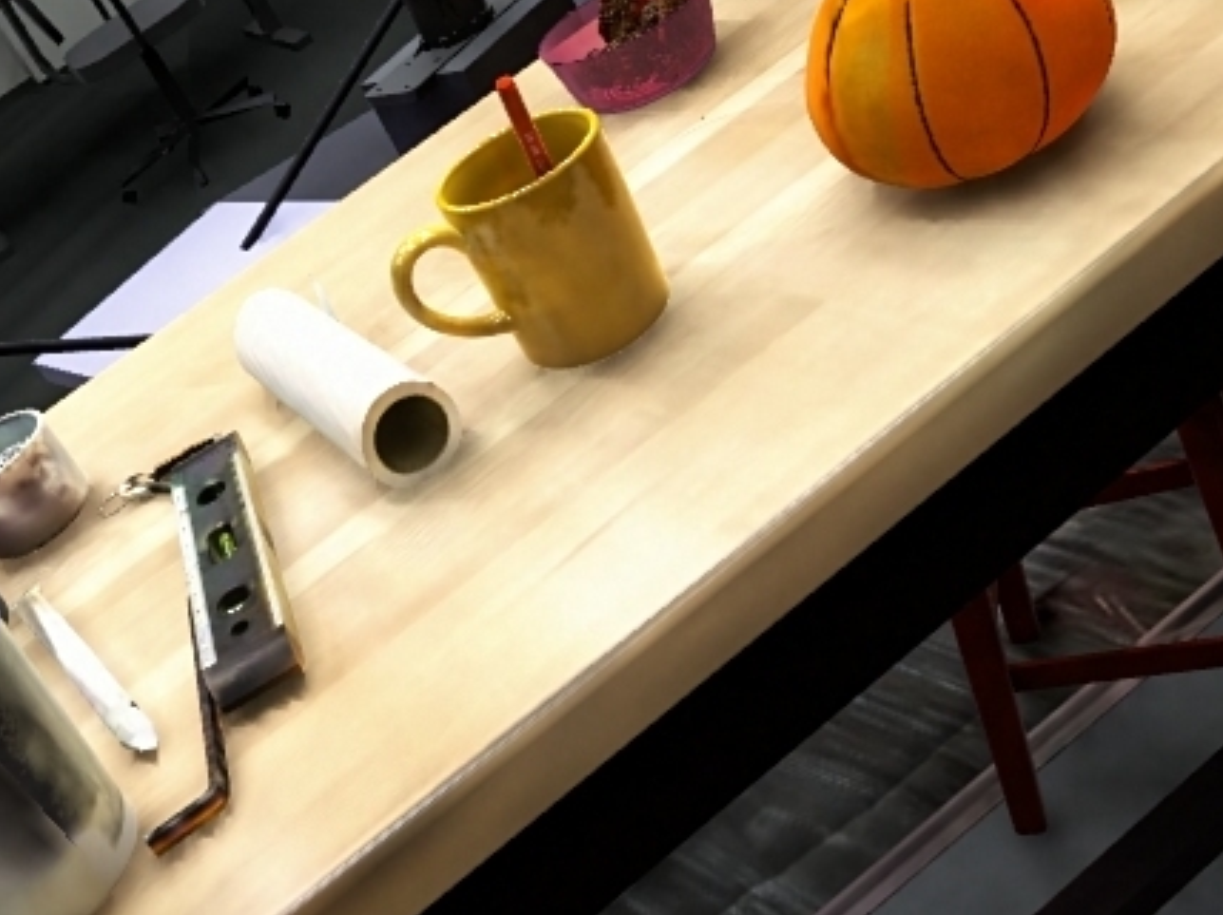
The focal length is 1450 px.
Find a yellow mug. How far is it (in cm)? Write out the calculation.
Position in the image: (540, 246)
Edges: (404, 310), (635, 207)
Apparent span = √((635 − 404)² + (310 − 207)²) = 253 px
True span ≈ 12.1 cm
Distance = focal length × true span / apparent span = 1450 × 12.1 / 253 = 69.3 cm
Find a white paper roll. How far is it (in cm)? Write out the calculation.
Position in the image: (343, 406)
Edges: (310, 424), (376, 348)
Apparent span = √((376 − 310)² + (424 − 348)²) = 101 px
True span ≈ 5.4 cm
Distance = focal length × true span / apparent span = 1450 × 5.4 / 101 = 77.5 cm
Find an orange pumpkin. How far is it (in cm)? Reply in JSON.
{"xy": [910, 64], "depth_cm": 62.5}
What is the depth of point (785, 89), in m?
0.85
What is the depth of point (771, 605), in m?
0.57
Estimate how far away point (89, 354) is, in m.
1.62
